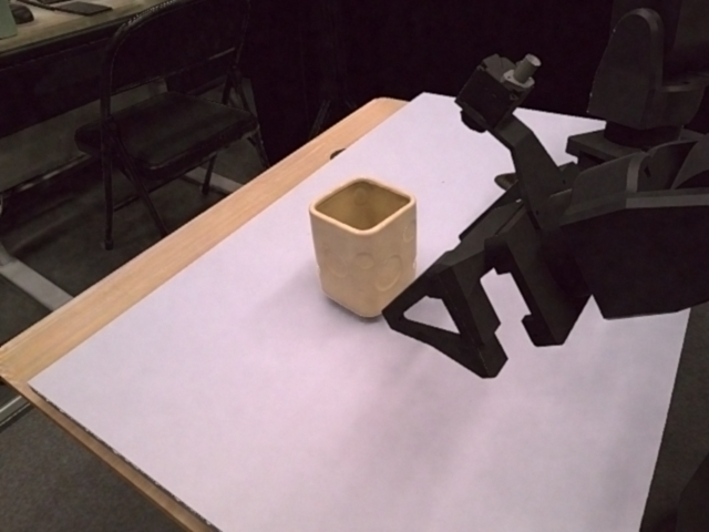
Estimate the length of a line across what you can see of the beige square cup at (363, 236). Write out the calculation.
True span ≈ 14.1 cm
Edges: (361, 176), (366, 316)
Apparent span = √((366 - 361)² + (316 - 176)²) = 140 px
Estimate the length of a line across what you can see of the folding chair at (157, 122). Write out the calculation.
True span ≈ 50.9 cm
Edges: (75, 133), (250, 111)
Apparent span = √((250 - 75)² + (133 - 111)²) = 176 px
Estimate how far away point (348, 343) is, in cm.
49.3
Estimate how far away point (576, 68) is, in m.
1.440
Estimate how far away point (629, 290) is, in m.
0.228
